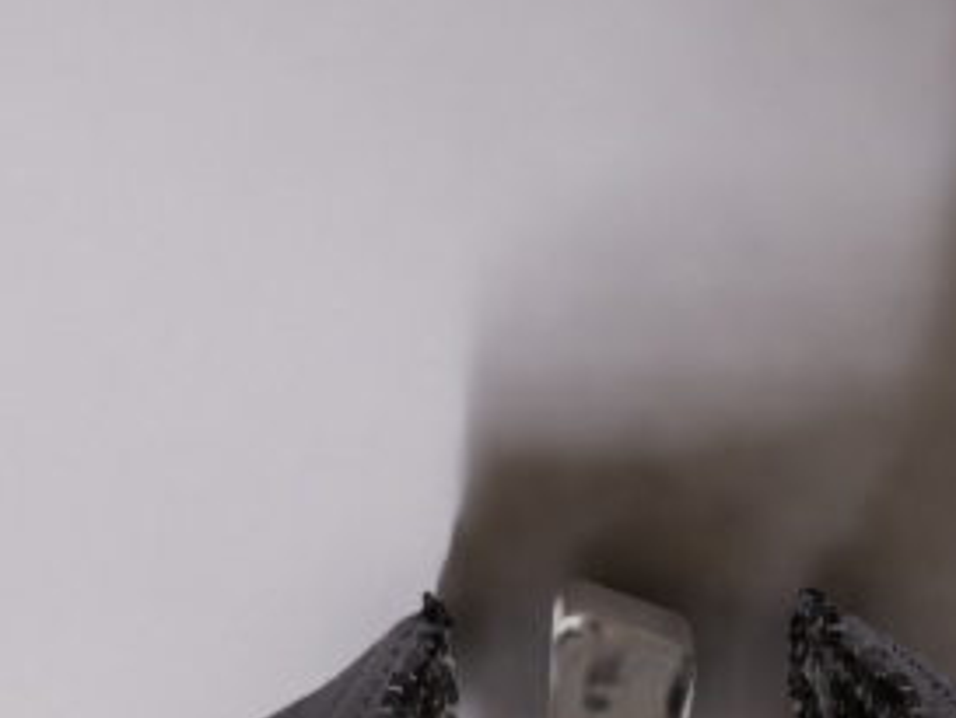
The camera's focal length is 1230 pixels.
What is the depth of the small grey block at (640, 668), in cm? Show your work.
True size ≈ 1.8 cm
Edge pixels: (550, 661), (696, 673)
Size in the image = √((696 - 550)² + (673 - 661)²) = 146 px
Depth = focal length · true size / size in the image = 1230 · 1.8 / 146 = 15.2 cm
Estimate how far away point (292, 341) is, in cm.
14.3
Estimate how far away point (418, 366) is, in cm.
14.4
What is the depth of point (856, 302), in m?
0.14
